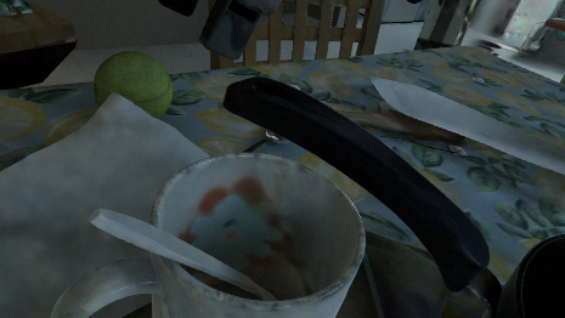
Which object, the black saucepan at pixel column 559, row 305 or the white plastic knife at pixel column 153, row 237, has more distance to the camera?
a) the white plastic knife b) the black saucepan
-> b
closer one? pixel column 130, row 226 / pixel column 498, row 121
a) pixel column 498, row 121 b) pixel column 130, row 226
-> b
Determine whether pixel column 340, row 78 is located at a distance greater than 100 cm from the camera.
a) No b) Yes
-> a
Say the depth of the flat pale pointed slab at pixel column 417, row 98.
a) 49.8 cm b) 86.7 cm c) 151.0 cm
-> a
Is pixel column 524, row 152 further back in the scene than pixel column 286, row 74?
a) No b) Yes
-> a
Let me check the distance from the flat pale pointed slab at pixel column 417, row 98 to the white plastic knife at pixel column 153, row 237.
a) 45.6 cm b) 94.2 cm
-> a
Could you estimate how far pixel column 90, row 83 is from the camera?
a) 59.3 cm b) 19.3 cm c) 40.8 cm d) 28.1 cm
-> c
Distance between pixel column 524, row 152 and the black saucepan at pixel column 559, row 305 please
a) 51.5 cm b) 36.1 cm c) 25.3 cm
-> c
